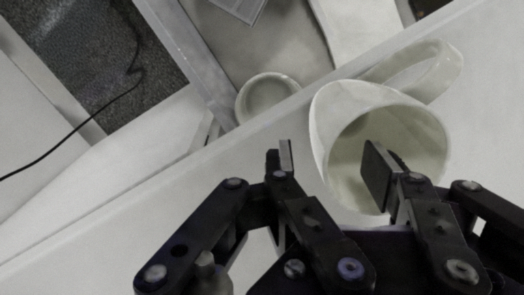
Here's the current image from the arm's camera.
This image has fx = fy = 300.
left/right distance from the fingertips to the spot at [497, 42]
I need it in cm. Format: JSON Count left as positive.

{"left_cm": -14.8}

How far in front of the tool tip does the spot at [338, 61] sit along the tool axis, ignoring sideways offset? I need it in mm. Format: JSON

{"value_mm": 284}

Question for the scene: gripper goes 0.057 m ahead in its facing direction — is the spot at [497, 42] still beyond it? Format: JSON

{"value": true}

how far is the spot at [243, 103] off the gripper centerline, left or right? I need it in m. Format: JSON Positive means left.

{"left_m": 0.070}

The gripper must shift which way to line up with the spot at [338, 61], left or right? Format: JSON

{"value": "right"}

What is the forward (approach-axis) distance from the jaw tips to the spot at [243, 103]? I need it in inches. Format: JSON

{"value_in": 10.5}

